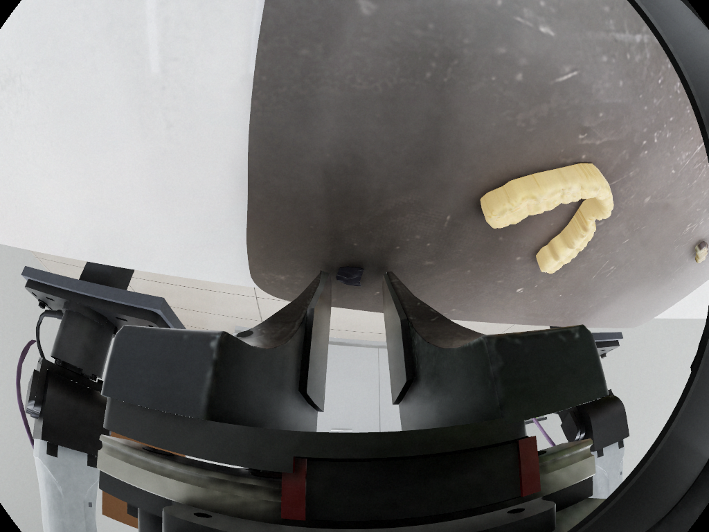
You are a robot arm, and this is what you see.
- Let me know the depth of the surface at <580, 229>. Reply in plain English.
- The distance from the camera to the surface at <580, 229> comes out to 107 millimeters.
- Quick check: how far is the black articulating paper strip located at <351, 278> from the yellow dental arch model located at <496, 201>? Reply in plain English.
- The distance separating the black articulating paper strip located at <351, 278> and the yellow dental arch model located at <496, 201> is roughly 84 millimeters.
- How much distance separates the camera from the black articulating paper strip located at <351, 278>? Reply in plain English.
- The camera sees the black articulating paper strip located at <351, 278> at a depth of 156 millimeters.
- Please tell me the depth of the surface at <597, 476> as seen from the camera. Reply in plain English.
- The scene depth at the surface at <597, 476> is 202 millimeters.
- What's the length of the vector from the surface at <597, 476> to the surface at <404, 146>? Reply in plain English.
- From the surface at <597, 476> to the surface at <404, 146> it is 421 millimeters.
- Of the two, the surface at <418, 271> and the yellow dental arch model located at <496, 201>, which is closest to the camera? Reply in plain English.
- Out of the surface at <418, 271> and the yellow dental arch model located at <496, 201>, closest to the camera is the yellow dental arch model located at <496, 201>.
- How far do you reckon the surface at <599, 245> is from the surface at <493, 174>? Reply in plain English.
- A string stretched from the surface at <599, 245> to the surface at <493, 174> would measure 100 millimeters.
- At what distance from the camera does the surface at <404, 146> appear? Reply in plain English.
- The surface at <404, 146> appears at a camera distance of 91 millimeters.
